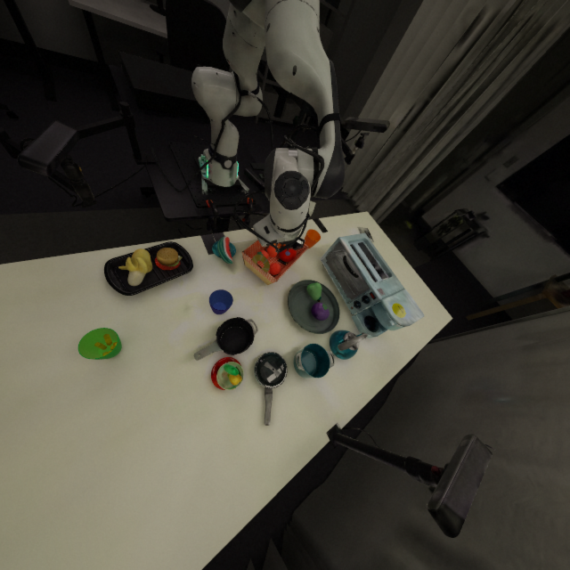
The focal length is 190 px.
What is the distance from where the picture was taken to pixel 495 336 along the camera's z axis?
1491 millimetres

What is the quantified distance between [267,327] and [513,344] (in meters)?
1.736

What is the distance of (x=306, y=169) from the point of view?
412 mm

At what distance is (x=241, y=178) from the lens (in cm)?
107.7

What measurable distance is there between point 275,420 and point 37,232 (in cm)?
196.0

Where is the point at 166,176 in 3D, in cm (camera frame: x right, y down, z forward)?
(-55.3, -50.7, 90.7)

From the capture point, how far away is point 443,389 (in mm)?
1309

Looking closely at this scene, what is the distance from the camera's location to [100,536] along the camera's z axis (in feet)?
1.333

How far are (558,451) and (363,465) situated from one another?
2.696 feet

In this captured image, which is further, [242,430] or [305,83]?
[242,430]

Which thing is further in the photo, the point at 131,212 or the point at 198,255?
the point at 131,212

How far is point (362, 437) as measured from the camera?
135.9cm

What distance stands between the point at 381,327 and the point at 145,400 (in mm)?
912

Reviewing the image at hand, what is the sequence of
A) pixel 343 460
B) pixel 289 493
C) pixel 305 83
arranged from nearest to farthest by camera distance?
pixel 305 83, pixel 289 493, pixel 343 460

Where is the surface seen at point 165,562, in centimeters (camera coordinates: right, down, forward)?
(-25.9, 60.1, 41.9)

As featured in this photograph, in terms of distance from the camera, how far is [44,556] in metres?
0.375

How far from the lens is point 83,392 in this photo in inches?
19.54

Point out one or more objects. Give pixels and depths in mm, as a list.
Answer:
- pot [229,335]: 682 mm
- toy toaster oven [356,278]: 828 mm
